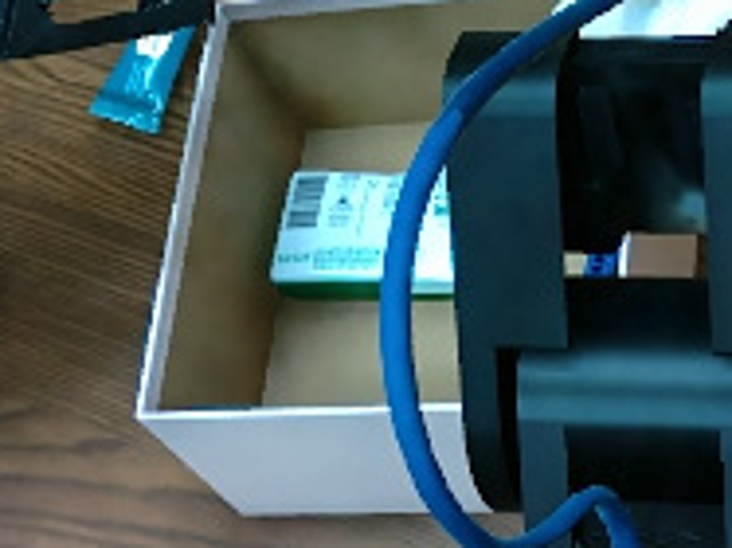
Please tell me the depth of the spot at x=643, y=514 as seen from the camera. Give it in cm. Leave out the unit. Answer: 57.0
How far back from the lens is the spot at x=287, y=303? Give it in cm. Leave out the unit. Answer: 100.5
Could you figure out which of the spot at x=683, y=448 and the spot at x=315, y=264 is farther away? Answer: spot at x=315, y=264
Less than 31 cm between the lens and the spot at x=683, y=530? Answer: no
